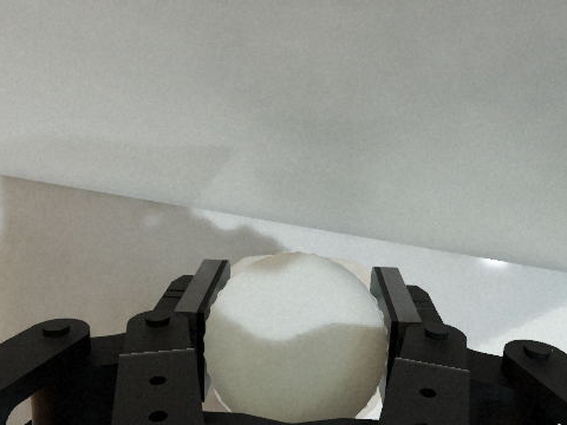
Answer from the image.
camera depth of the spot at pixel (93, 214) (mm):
334
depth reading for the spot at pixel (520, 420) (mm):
105
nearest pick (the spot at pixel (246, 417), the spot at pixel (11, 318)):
spot at pixel (246, 417)
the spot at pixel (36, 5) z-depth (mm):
125
